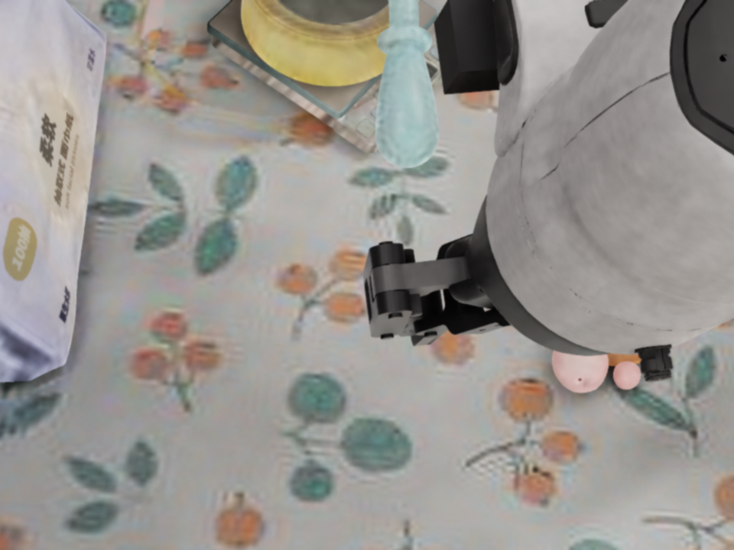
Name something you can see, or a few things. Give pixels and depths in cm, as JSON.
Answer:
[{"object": "silver scale", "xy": [342, 107], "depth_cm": 104.5}, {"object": "light blue toy hammer", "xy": [408, 79], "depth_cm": 89.4}]

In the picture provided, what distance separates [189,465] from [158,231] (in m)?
0.14

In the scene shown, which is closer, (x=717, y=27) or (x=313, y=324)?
(x=717, y=27)

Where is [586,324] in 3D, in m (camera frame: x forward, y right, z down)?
(0.556, 0.065, 0.015)

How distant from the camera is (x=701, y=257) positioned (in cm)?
46.2

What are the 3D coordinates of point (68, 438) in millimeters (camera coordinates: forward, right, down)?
(949, -153, 84)

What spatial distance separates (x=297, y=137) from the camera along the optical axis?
105.6 centimetres

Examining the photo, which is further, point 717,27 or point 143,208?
point 143,208

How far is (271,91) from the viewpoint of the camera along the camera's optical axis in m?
1.07

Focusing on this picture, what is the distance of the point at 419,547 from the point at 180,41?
1.108 ft

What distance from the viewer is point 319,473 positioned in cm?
95.2

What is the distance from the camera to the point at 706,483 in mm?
970

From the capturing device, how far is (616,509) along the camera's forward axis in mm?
957

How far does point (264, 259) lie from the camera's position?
101.3 cm

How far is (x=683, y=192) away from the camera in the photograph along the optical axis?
17.37 inches

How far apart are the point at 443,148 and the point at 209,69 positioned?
0.14 meters

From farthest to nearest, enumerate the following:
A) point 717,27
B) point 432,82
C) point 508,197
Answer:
point 432,82 → point 508,197 → point 717,27

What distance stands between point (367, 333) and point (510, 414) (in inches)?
3.45
